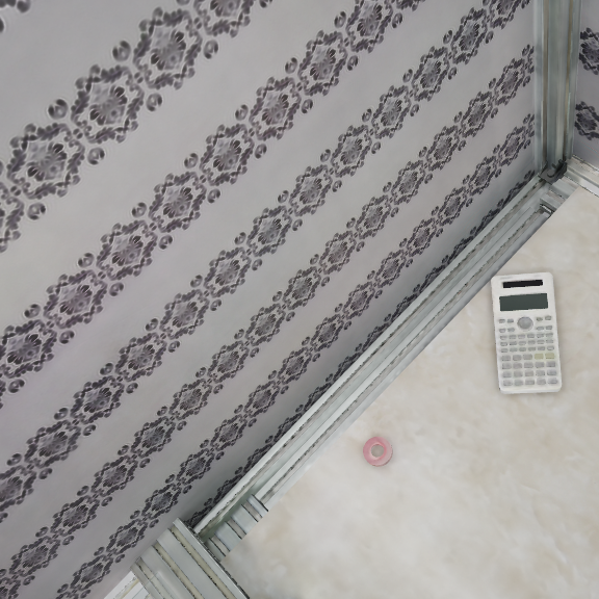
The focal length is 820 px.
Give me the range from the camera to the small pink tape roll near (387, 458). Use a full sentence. The z-distance from the camera to the small pink tape roll near (387, 458) is 1.033 m.
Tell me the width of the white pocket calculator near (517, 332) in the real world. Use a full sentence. The real width of the white pocket calculator near (517, 332) is roughly 0.076 m.
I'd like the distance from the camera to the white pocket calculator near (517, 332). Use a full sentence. The white pocket calculator near (517, 332) sits 1.052 m from the camera.
